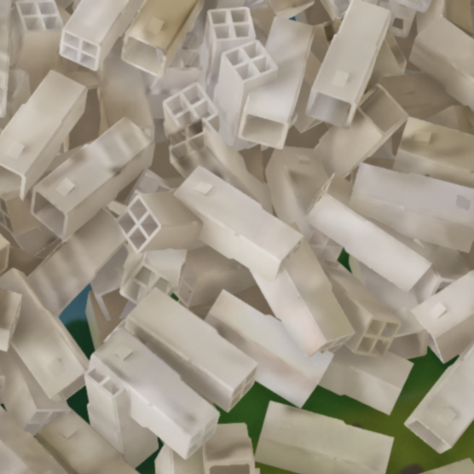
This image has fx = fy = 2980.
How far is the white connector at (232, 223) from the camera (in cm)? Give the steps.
Actual size ≈ 2.6 cm
Edge pixels: (178, 187), (284, 257)
Size in pixels = √((284 − 178)² + (257 − 187)²) = 127 px
Distance = focal length × actual size ÷ size in pixels = 2980 × 2.6 ÷ 127 = 61.0 cm
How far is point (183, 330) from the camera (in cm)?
58.5
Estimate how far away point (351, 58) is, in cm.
61.1
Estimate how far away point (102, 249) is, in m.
0.599
